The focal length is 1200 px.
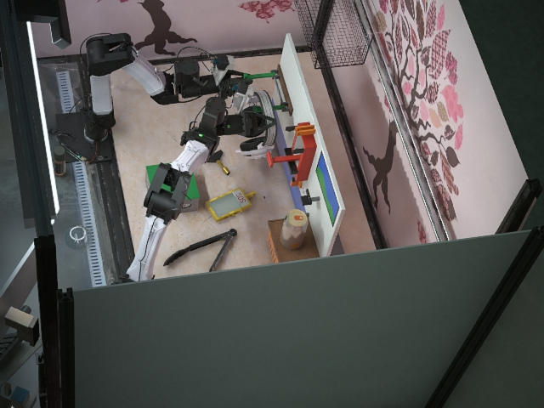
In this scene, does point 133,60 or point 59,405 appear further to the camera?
point 133,60

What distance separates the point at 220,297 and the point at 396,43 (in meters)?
1.150

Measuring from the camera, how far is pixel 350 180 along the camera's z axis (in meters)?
3.638

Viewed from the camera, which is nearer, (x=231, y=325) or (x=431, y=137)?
(x=231, y=325)

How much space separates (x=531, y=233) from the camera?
2.517 meters

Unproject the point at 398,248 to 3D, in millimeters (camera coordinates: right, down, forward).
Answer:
(259, 92, 2456)

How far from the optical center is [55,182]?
3492 millimetres

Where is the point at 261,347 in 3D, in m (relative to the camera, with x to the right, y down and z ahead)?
(-0.024, 0.325, 2.720)

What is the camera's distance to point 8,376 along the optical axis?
8.856ft

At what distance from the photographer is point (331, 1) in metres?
3.756

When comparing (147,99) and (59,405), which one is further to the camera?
(147,99)

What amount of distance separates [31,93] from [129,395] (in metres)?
0.747

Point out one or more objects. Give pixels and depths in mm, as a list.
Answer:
- drink container (291, 230): 3255 mm
- small spice mill (61, 160): 3436 mm
- glass dish (76, 238): 3371 mm

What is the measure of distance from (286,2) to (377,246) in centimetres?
83.9

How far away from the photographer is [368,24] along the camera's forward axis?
3438mm

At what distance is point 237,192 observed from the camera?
354.0cm

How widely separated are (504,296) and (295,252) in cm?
78.6

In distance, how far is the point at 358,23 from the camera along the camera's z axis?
11.803 feet
